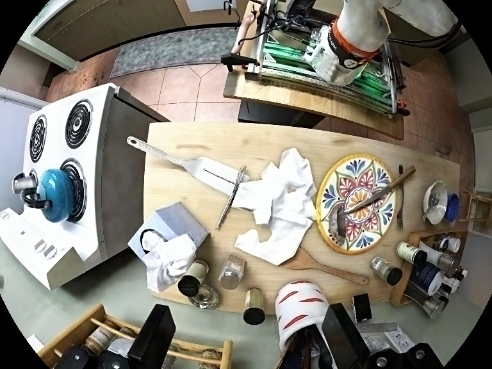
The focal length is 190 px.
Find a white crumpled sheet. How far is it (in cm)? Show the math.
Position in the image: (283, 206)
Edges: (246, 252), (304, 158)
Span in pixels = √((304 - 246)² + (252 - 158)²) = 110 px
Actual span ≈ 26.9 cm
Distance = focal length · actual span / span in pixels = 190 · 26.9 / 110 = 46.5 cm
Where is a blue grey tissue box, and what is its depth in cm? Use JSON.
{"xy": [169, 261], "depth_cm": 31.0}
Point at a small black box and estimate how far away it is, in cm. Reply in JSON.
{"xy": [362, 301], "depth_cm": 41.3}
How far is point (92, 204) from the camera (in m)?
0.460
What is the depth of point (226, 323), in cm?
41.3
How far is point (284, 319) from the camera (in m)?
0.327
